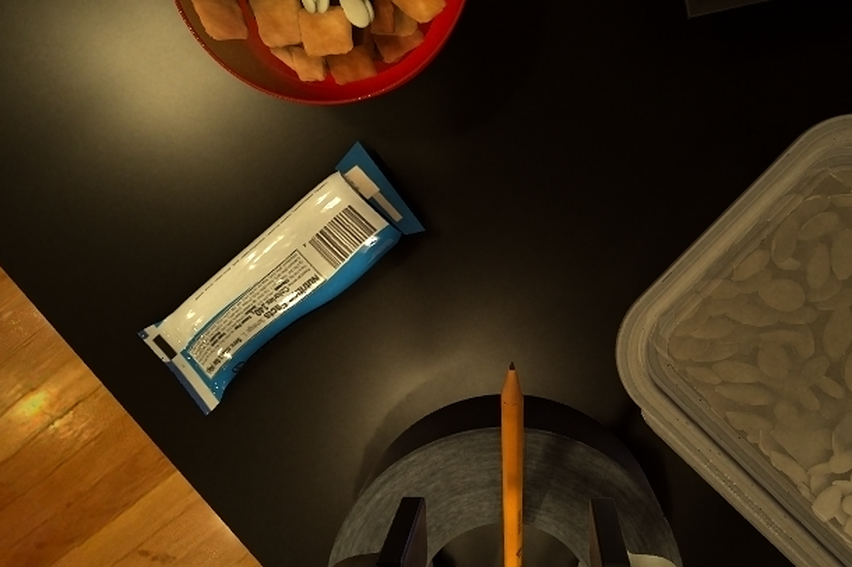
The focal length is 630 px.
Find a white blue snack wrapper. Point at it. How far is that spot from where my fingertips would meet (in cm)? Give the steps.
Where the fingertips would meet: at (507, 526), depth ≈ 18.9 cm
White blue snack wrapper: at (219, 347), depth ≈ 29.0 cm
Forward = object depth - fingertip depth = 29.0 - 18.9 = 10.1 cm
Right of the fingertips ≈ -13.4 cm
Down from the fingertips ≈ -4.1 cm
Distance = √(forward² + right² + down²) = √(10.1² + (-13.4)² + (-4.1)²) = 17.3 cm
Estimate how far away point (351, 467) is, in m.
0.31
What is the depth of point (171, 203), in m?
0.30
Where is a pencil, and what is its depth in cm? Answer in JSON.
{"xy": [514, 545], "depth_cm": 26.5}
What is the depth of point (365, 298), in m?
0.30
